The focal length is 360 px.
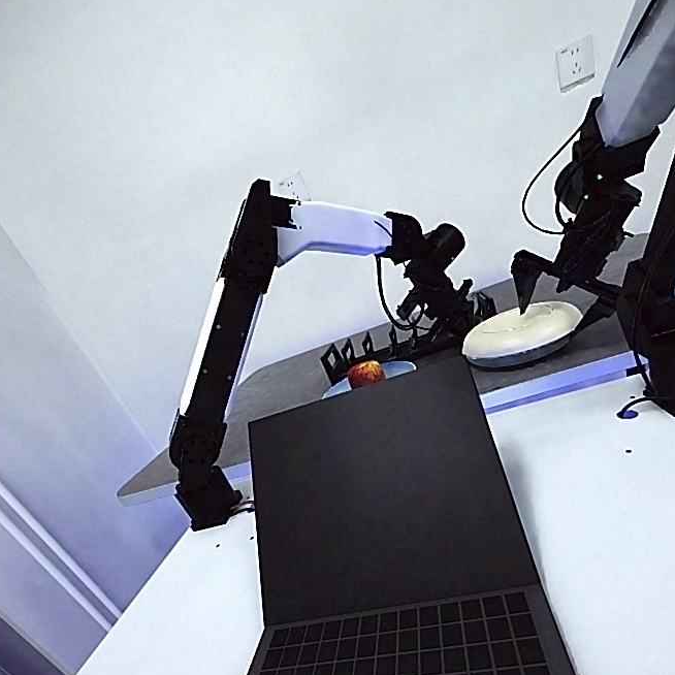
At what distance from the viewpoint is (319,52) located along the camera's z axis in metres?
1.156

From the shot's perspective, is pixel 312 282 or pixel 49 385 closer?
pixel 312 282

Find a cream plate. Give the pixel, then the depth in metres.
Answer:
(533, 332), 0.511 metres

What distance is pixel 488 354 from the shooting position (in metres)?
0.545

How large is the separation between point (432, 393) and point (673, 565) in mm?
197

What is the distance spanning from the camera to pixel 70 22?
1.296 m

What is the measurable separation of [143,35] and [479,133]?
101.4 centimetres

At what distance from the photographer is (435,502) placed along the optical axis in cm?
25.0

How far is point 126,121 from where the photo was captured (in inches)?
52.50

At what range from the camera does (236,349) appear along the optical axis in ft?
1.610

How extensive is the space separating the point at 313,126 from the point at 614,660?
1.327 meters

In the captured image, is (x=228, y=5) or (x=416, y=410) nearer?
(x=416, y=410)

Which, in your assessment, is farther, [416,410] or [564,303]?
[564,303]

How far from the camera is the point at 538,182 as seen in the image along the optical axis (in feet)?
3.587

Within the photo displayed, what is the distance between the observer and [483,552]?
222 mm

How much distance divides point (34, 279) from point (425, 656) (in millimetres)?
1856

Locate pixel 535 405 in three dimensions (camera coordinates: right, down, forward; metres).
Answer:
(0.266, 0.096, 0.431)

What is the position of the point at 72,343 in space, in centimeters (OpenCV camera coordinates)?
(-103.9, 6.7, 157.1)
